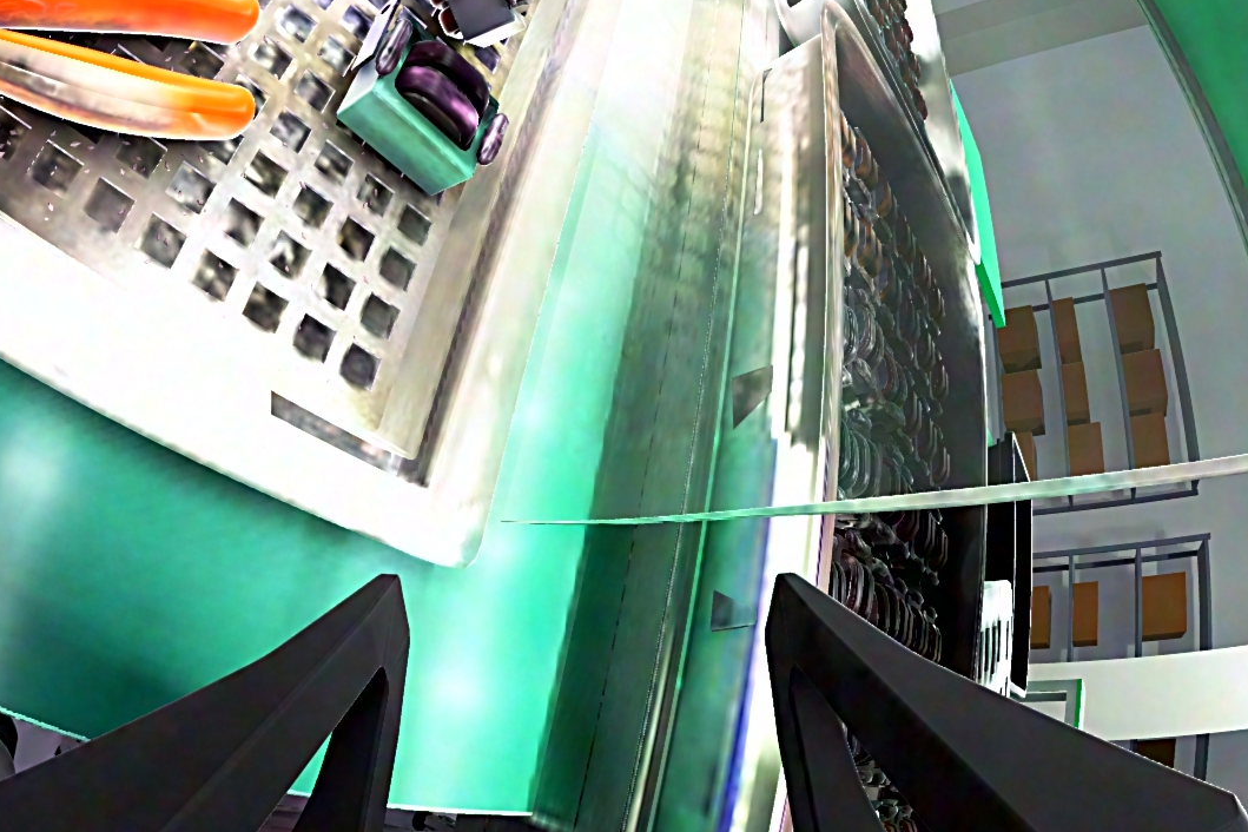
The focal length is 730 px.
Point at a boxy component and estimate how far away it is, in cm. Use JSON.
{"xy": [434, 86], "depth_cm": 19.9}
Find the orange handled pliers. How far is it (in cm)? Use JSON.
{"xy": [140, 106], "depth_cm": 14.4}
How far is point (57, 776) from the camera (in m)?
0.040
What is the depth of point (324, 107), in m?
0.210
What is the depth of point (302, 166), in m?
0.200
